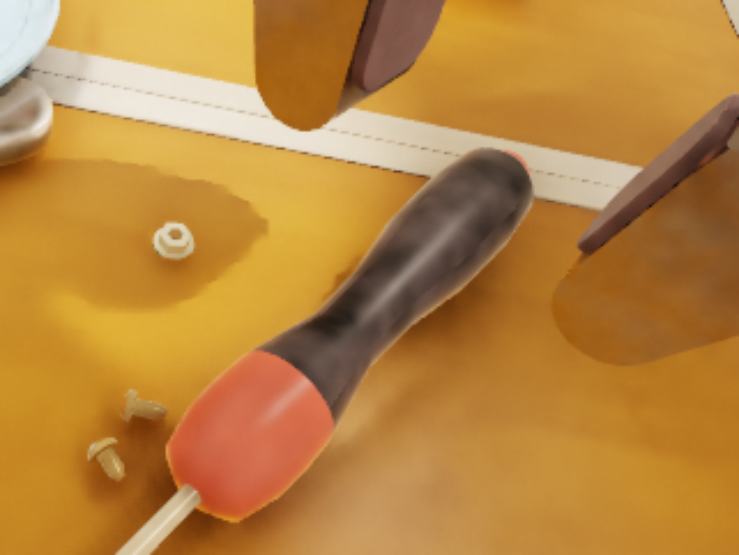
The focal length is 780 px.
the long screwdriver near (x=233, y=457) depth estimate: 5.5 in.
depth at the spot at pixel (x=595, y=252): 5.6 in.
the spot at pixel (x=275, y=238) depth estimate: 8.1 in.
the spot at pixel (x=249, y=519) camera depth: 6.3 in.
